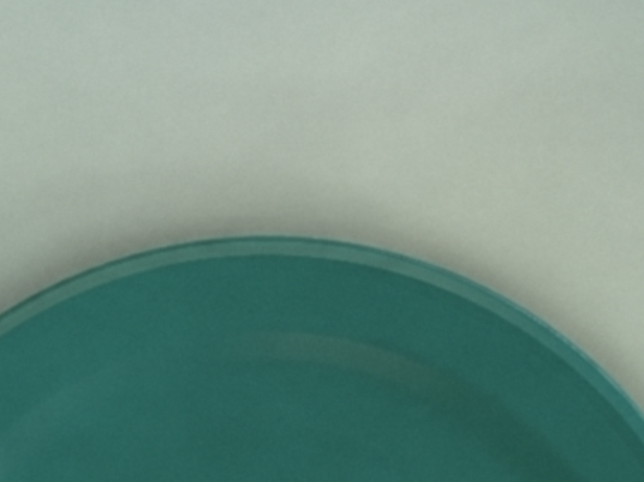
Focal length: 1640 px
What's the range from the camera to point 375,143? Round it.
Point 375,143 lies at roughly 12in from the camera.
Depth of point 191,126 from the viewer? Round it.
Looking through the camera, point 191,126 is about 12in away.
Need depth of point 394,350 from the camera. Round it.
The estimated depth of point 394,350 from the camera is 11in.
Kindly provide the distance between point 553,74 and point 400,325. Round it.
The Euclidean distance from point 553,74 to point 400,325 measures 2in.
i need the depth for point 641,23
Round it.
The estimated depth of point 641,23 from the camera is 12in.
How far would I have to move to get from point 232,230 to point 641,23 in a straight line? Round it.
The actual distance between point 232,230 and point 641,23 is close to 3in.
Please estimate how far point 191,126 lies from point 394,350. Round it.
The segment joining point 191,126 and point 394,350 has a length of 2in.
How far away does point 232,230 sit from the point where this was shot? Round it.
Along the camera's viewing axis, point 232,230 is 12in out.
